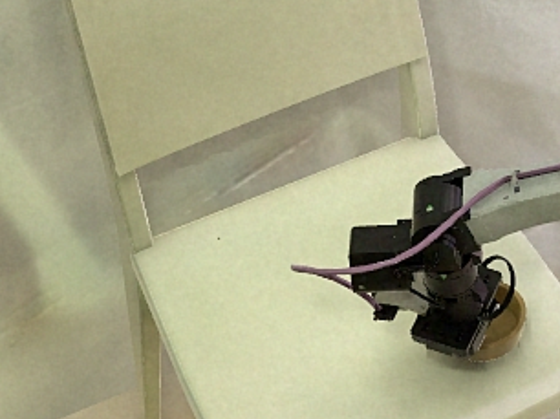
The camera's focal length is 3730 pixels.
Prompt: The spot at 257,355 — depth (cm)?
Response: 406 cm

Prompt: Compute the depth of the chair at 226,322 in camera coordinates. In cm, please.
Response: 409 cm

Prompt: Estimate the camera's range to the spot at 366,171. In cm, please.
Response: 421 cm

Prompt: Distance, the spot at 471,376 to the chair at 226,322 (cm)?
Response: 28 cm

Prompt: Checking: how far is the spot at 75,32 from my camera right now (cm)?
Response: 396 cm

Prompt: How far is the spot at 257,355 to the spot at 299,354 (cm)?
Response: 5 cm

Prompt: Camera-to-spot at 473,319 range (cm)?
Response: 389 cm

Prompt: Along the viewing direction, how far away is the spot at 471,376 (cm)?
Response: 401 cm

